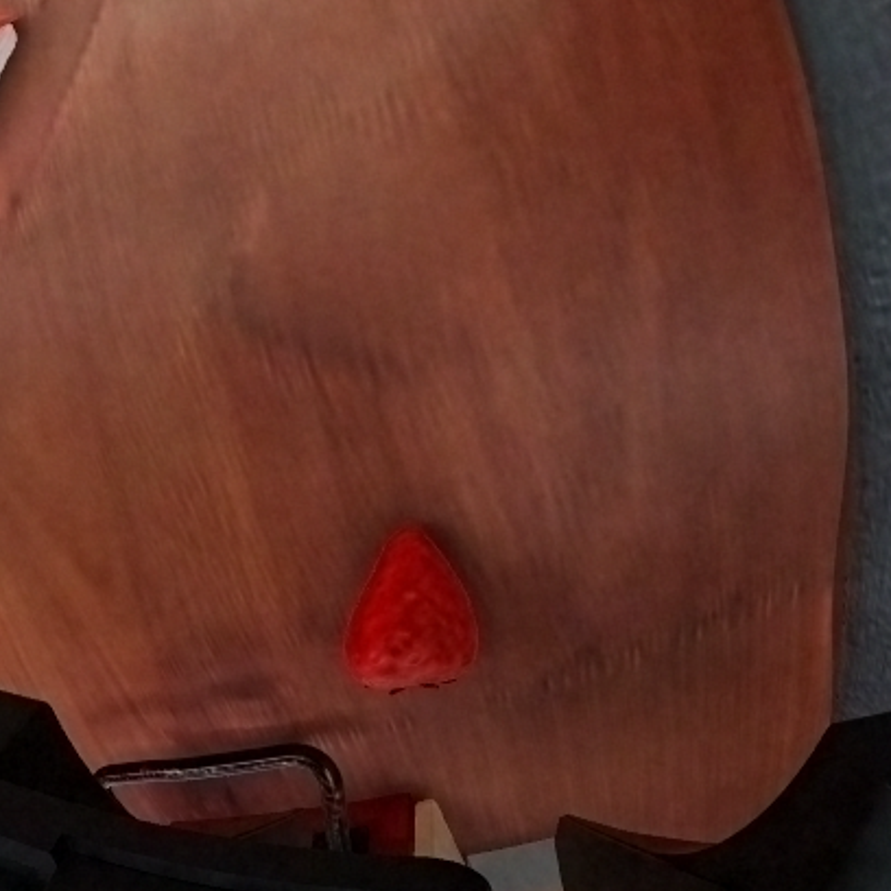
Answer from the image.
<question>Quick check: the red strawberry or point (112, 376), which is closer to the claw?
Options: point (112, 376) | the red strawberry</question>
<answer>the red strawberry</answer>
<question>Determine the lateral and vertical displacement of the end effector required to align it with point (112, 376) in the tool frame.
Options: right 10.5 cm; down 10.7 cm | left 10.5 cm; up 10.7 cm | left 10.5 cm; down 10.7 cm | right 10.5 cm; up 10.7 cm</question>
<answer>left 10.5 cm; up 10.7 cm</answer>
